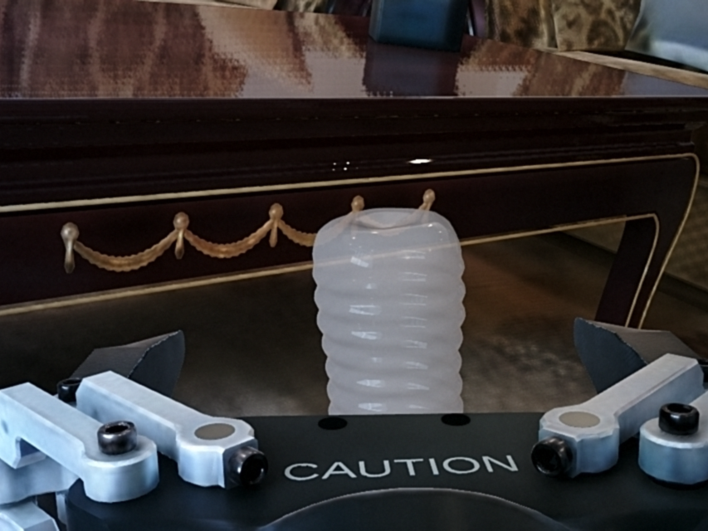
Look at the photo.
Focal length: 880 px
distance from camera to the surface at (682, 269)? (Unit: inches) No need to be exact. 76
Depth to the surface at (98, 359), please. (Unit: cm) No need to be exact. 18
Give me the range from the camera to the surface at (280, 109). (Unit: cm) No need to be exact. 85
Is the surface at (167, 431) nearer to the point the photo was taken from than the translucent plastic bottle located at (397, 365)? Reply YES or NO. YES
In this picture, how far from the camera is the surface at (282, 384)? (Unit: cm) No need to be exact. 138
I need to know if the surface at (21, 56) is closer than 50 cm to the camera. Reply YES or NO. NO
